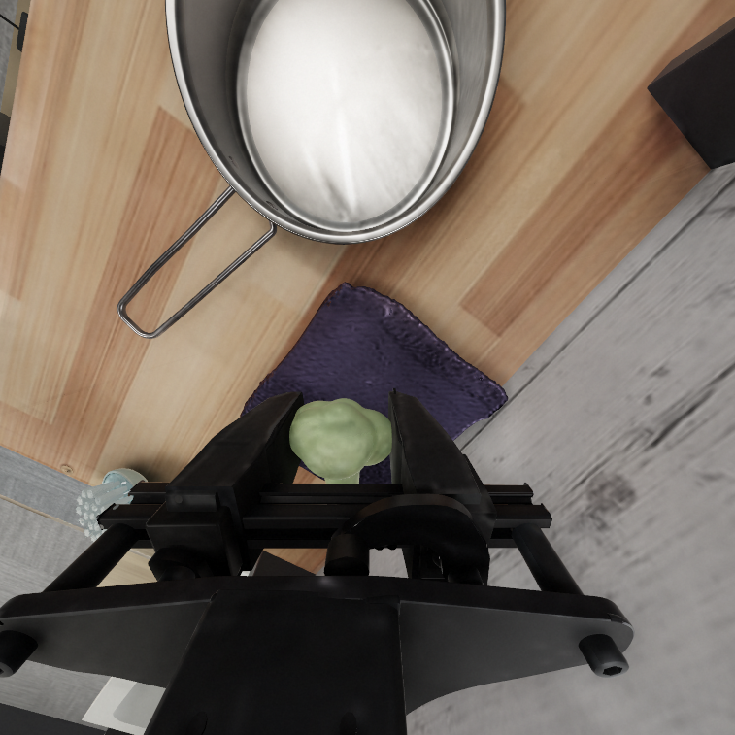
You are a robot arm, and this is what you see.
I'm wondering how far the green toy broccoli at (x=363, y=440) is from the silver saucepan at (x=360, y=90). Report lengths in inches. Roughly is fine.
~5 inches
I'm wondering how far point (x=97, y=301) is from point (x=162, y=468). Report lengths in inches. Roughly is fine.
~4 inches
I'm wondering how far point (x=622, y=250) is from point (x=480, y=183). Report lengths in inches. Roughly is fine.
~3 inches
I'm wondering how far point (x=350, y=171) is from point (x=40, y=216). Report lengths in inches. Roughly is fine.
~6 inches
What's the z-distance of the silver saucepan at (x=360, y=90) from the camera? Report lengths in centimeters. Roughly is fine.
I'd estimate 10 centimeters.
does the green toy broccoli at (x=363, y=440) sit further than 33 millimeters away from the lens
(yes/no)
yes
